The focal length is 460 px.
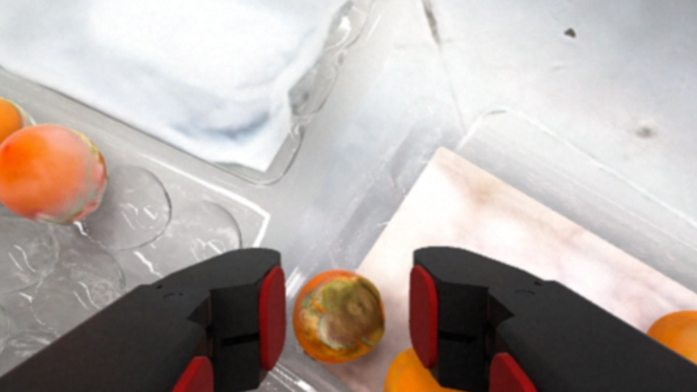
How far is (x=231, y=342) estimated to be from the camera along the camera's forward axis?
15.7cm

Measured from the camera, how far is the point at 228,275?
16.4cm

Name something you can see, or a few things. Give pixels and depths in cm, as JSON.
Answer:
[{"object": "white sheet", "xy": [212, 84], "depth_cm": 26.4}, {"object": "orange persimmon", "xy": [334, 316], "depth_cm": 19.2}]

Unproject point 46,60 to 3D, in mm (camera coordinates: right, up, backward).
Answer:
(-169, 75, -256)

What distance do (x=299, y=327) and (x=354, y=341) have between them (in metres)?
0.02

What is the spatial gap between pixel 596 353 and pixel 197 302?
10.3 centimetres

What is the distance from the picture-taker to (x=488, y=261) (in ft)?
0.59

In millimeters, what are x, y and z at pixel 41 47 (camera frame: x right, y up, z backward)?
(-175, 84, -262)

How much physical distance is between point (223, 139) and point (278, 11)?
8.9 cm

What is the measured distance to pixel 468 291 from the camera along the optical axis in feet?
0.51

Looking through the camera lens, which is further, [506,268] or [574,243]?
[574,243]

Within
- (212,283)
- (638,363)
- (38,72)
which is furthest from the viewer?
(38,72)

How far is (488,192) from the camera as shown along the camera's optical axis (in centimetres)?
24.1

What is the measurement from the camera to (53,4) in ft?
0.89

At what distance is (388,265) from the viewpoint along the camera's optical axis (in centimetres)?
23.8

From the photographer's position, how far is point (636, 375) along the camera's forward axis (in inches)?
3.73

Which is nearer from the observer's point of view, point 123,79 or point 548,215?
point 548,215

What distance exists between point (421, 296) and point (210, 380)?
0.08 m
